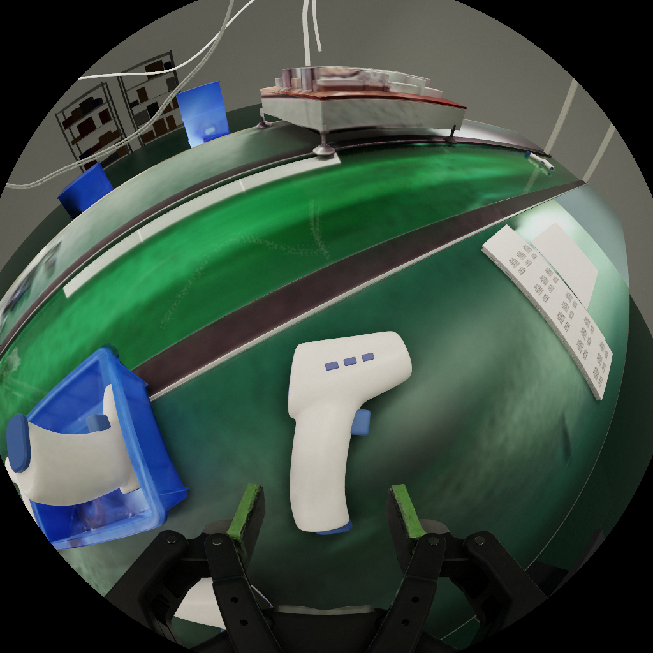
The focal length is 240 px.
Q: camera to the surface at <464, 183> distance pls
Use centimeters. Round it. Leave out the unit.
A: 41
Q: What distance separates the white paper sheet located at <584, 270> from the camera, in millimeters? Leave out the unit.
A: 266
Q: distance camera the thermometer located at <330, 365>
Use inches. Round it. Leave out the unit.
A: 6
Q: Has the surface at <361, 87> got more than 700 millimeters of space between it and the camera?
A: No
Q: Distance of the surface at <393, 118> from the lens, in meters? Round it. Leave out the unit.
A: 0.41
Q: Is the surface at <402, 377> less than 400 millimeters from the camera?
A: Yes
